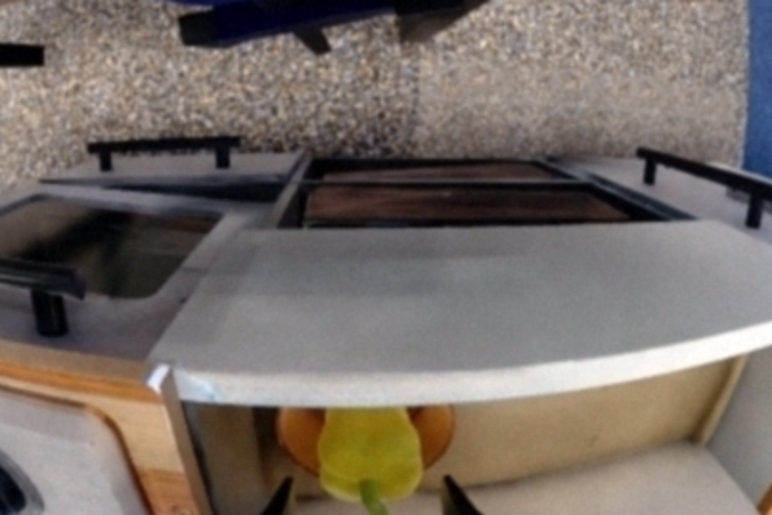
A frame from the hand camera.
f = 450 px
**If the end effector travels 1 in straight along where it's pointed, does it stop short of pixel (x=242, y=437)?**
yes

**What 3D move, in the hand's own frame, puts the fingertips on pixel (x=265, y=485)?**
In the tool frame, the offset from the fingertips to pixel (x=265, y=485) is 2.4 in to the left, 2.3 in down and 3.6 in forward.

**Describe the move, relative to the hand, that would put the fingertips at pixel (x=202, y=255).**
I'd say 4.4 in to the left, 3.3 in up and 5.6 in forward.

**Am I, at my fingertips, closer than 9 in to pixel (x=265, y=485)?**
yes

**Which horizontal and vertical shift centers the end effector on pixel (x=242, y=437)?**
2.3 in to the left and 0.0 in up in the gripper frame.

